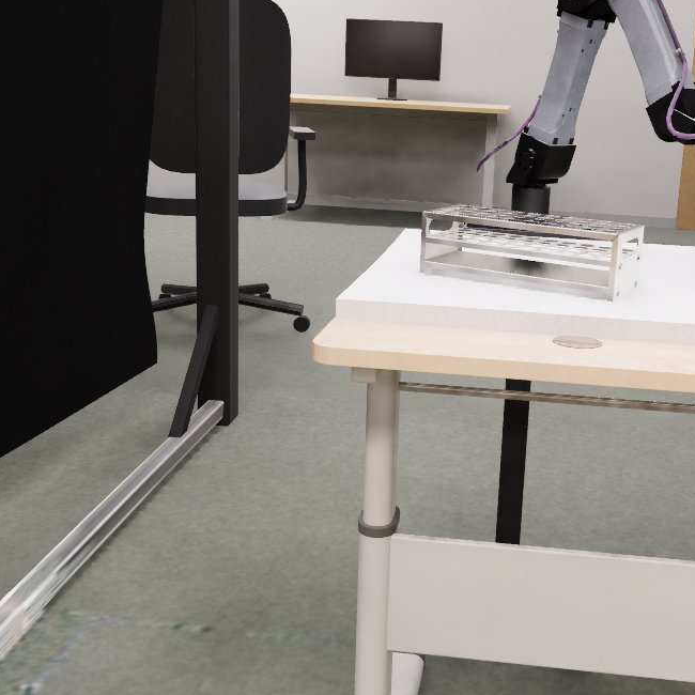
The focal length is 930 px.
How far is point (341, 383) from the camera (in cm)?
275.5
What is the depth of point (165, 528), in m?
1.85
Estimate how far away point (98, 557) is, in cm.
172.9
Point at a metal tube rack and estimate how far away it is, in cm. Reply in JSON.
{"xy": [438, 247], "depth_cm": 116.3}
